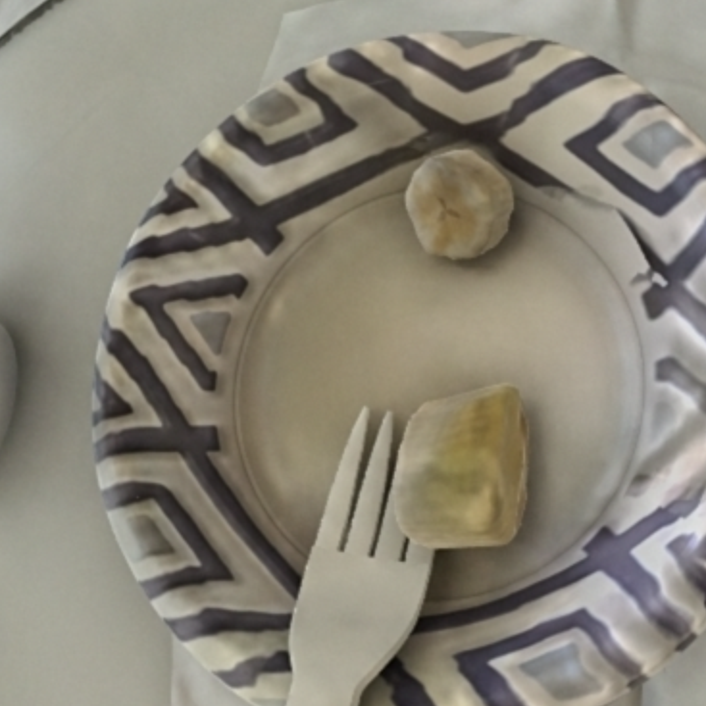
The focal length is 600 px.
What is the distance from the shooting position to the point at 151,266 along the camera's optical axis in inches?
5.41

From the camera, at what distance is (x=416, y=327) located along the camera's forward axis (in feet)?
0.475

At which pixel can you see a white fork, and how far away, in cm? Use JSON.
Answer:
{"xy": [337, 587], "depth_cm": 11.5}

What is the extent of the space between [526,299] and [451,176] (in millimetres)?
35

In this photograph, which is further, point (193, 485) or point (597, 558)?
point (193, 485)

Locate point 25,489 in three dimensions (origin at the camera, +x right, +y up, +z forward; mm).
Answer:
(-110, -40, 177)

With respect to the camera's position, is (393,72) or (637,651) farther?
(393,72)

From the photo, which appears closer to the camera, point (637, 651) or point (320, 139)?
point (637, 651)

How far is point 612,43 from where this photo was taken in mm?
157

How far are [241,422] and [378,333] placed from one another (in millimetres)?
41

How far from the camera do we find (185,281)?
144 mm

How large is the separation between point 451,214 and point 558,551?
78 millimetres

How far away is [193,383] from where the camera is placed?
0.145m

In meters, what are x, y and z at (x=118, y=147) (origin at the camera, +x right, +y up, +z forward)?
(-0.090, 0.076, 0.207)

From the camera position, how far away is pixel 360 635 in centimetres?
10.3

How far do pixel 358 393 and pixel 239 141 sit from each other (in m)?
0.067

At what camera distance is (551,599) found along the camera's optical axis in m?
0.104

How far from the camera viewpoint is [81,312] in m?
0.188
